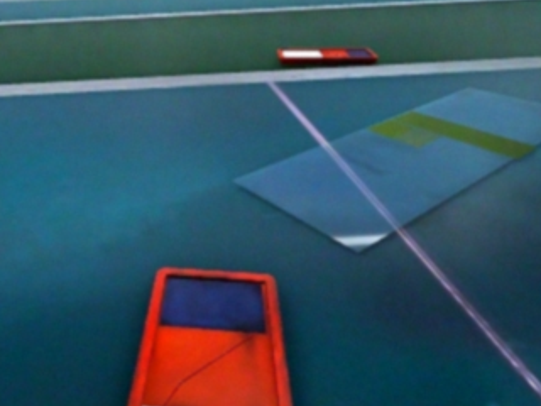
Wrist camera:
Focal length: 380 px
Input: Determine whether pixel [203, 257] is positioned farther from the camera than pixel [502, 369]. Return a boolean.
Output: True
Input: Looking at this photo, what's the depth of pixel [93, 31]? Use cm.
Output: 70.9 centimeters.
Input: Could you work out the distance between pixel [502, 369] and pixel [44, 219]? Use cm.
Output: 22.4 centimeters.
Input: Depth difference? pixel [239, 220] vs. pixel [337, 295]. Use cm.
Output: 3.9 centimeters.
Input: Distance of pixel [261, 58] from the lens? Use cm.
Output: 56.4 centimeters.
